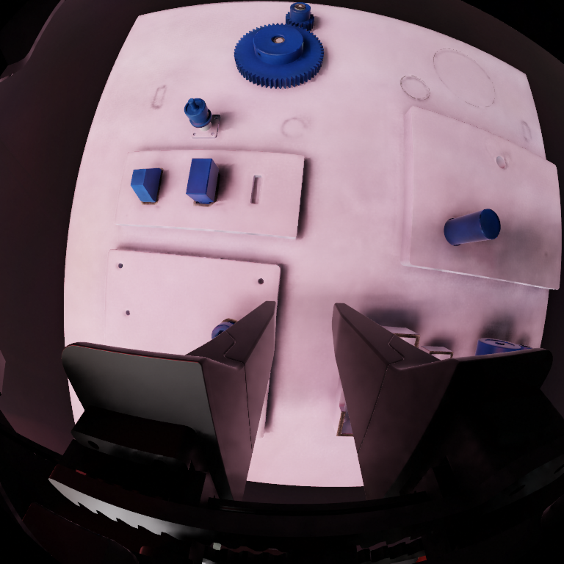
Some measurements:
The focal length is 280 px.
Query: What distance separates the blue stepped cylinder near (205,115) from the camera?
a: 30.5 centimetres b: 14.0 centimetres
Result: b
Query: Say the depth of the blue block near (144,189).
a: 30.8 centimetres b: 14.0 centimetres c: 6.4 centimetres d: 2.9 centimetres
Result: b
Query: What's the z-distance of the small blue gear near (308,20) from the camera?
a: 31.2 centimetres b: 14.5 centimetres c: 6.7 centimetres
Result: b
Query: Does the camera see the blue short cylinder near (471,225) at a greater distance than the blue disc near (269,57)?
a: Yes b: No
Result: b
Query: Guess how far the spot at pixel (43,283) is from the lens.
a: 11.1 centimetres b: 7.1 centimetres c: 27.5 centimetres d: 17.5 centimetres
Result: d
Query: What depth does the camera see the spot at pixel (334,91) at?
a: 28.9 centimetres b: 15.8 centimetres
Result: b
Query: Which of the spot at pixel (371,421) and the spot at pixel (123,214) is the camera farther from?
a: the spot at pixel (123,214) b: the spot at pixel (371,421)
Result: a
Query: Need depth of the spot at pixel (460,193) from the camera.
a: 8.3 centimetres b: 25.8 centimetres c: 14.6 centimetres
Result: c
